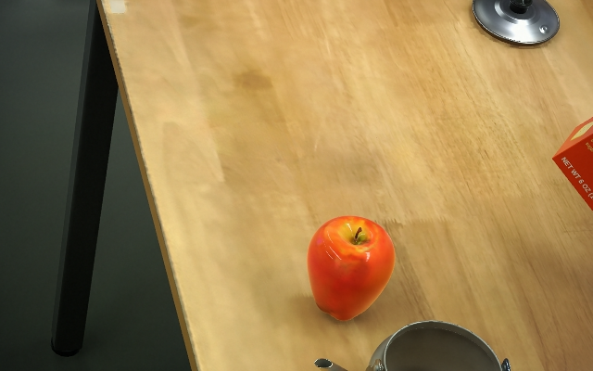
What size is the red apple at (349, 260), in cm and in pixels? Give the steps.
Actual span: about 8.9 cm
Edges: (323, 312), (370, 219)
Span in the image = sqrt((370 - 323)^2 + (312 - 219)^2) = 104 px
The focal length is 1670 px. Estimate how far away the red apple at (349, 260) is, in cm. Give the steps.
Depth = focal length * actual span / span in the image = 1670 * 8.9 / 104 = 142.9 cm
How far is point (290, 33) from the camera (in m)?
1.697
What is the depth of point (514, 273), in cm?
151.0
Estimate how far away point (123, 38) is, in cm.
164.5
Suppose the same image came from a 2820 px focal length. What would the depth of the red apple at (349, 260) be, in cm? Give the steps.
Depth = focal length * actual span / span in the image = 2820 * 8.9 / 104 = 241.3 cm
